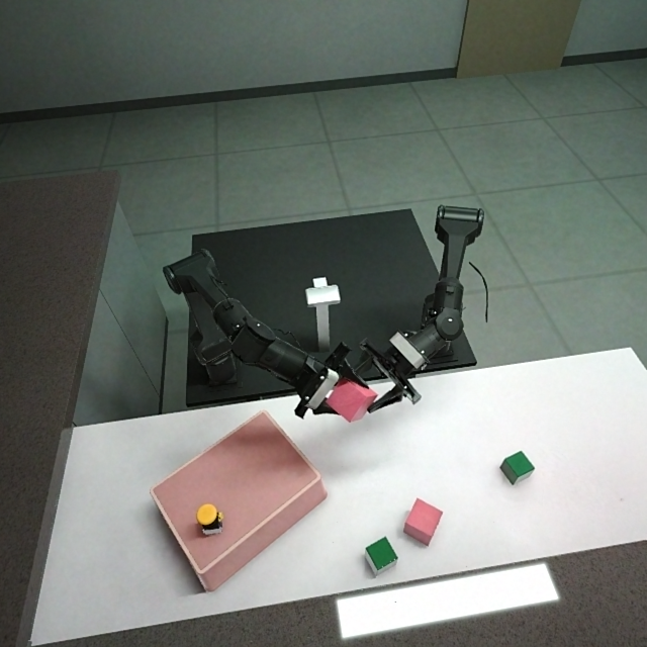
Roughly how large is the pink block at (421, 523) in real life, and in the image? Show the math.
Physical span ≈ 8.1 cm
Edge pixels: (414, 538), (431, 505)
Span in pixels = √((431 - 414)² + (538 - 505)²) = 37 px
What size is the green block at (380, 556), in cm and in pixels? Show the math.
Physical span ≈ 5.8 cm
Edge pixels: (369, 563), (393, 549)
Span in pixels = √((393 - 369)² + (563 - 549)²) = 28 px
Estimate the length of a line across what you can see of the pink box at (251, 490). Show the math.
Physical span ≈ 30.0 cm
Edge pixels: (178, 542), (304, 454)
Span in pixels = √((304 - 178)² + (542 - 454)²) = 154 px
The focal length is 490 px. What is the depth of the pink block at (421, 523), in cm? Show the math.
Depth = focal length · physical span / span in pixels = 490 · 8.1 / 37 = 107.3 cm
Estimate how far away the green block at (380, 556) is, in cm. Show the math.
Depth = focal length · physical span / span in pixels = 490 · 5.8 / 28 = 101.5 cm
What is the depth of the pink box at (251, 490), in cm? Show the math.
Depth = focal length · physical span / span in pixels = 490 · 30.0 / 154 = 95.5 cm
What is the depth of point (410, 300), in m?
1.488
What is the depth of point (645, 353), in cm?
223.4
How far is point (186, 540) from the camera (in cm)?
95.7
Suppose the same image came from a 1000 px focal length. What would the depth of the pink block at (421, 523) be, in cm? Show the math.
Depth = focal length · physical span / span in pixels = 1000 · 8.1 / 37 = 218.9 cm
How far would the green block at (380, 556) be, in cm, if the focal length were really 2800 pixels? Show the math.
Depth = focal length · physical span / span in pixels = 2800 · 5.8 / 28 = 580.0 cm
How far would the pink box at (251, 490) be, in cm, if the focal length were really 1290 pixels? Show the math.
Depth = focal length · physical span / span in pixels = 1290 · 30.0 / 154 = 251.3 cm
